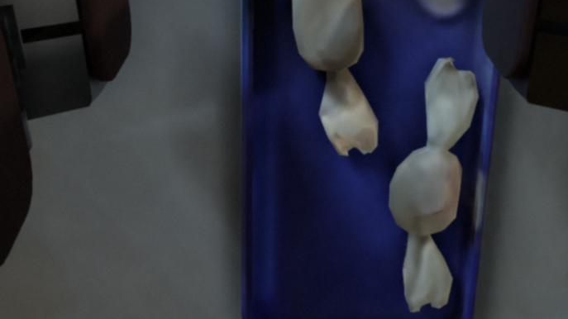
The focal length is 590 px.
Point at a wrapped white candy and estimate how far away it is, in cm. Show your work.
Position in the image: (324, 30)
Edges: (299, 52), (363, 44)
Apparent span = √((363 − 299)² + (52 − 44)²) = 64 px
Real span ≈ 1.9 cm
Distance = focal length × real span / apparent span = 590 × 1.9 / 64 = 17.5 cm
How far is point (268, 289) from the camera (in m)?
0.203
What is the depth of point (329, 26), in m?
0.169
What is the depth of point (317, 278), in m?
0.202
